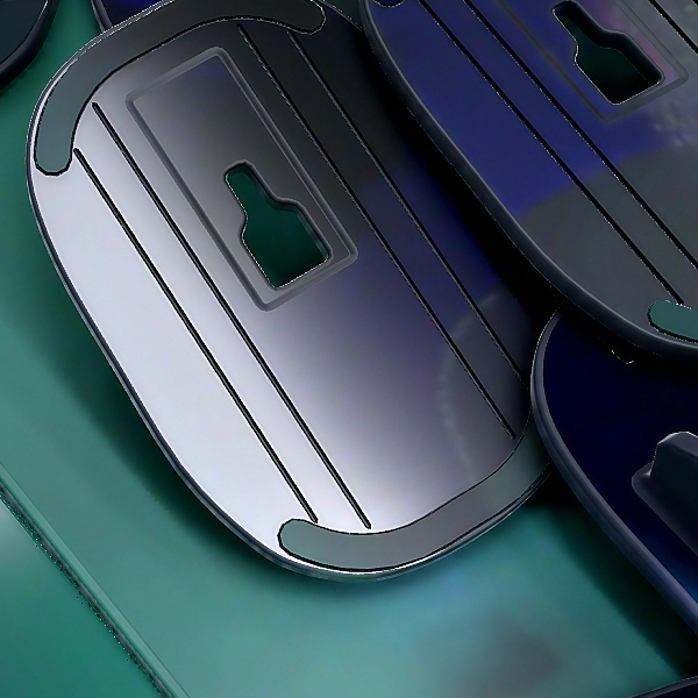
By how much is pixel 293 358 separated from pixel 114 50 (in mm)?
74

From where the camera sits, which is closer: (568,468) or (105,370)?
(568,468)

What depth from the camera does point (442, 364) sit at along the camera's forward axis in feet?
1.719

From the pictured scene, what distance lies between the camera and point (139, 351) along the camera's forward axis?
517 mm

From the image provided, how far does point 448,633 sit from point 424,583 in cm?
1.2

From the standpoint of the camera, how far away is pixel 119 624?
51.6cm

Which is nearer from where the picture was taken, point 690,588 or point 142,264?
point 690,588

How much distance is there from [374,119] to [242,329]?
53mm

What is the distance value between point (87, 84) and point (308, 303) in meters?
0.064

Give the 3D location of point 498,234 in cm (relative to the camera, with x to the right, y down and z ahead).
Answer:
(3.1, -2.3, 53.3)

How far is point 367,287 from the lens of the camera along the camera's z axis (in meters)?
0.527

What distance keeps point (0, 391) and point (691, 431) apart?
0.145 meters

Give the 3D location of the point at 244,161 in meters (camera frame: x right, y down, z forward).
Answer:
(-0.021, -0.038, 0.532)

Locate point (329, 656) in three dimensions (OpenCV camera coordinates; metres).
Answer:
(-0.004, 0.060, 0.510)

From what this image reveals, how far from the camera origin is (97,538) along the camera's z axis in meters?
0.527

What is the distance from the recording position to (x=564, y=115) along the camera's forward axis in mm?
531

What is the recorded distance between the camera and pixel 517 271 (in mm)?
531

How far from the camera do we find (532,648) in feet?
1.668

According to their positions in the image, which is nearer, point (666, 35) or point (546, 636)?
point (546, 636)

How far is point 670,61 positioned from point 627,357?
0.219ft

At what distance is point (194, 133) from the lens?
0.532 meters
